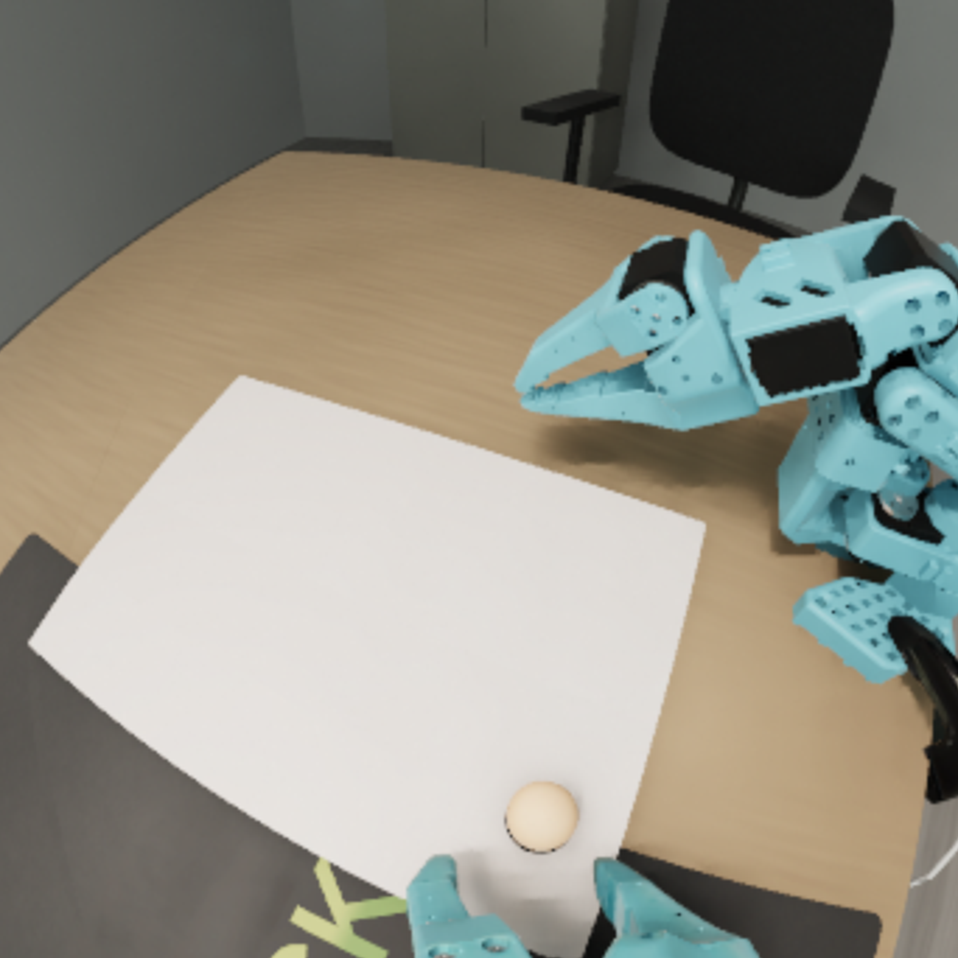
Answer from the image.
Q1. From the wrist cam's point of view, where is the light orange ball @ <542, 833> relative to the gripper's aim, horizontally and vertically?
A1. Left: 1 mm and up: 4 mm

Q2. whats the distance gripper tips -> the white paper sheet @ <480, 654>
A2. 99 mm

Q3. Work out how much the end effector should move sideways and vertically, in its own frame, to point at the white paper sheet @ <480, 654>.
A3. Left: 26 mm and up: 56 mm

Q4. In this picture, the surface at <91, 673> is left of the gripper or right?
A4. Left

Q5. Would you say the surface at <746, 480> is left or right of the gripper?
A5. Right

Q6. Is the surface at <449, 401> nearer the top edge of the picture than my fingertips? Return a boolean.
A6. True

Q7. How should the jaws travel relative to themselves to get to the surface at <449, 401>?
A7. Left: 53 mm, up: 186 mm and forward: 159 mm

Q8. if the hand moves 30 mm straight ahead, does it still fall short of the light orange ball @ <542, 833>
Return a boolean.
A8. False

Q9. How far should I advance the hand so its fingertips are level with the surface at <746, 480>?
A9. 139 mm

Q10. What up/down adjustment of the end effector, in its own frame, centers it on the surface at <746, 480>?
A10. Up: 139 mm

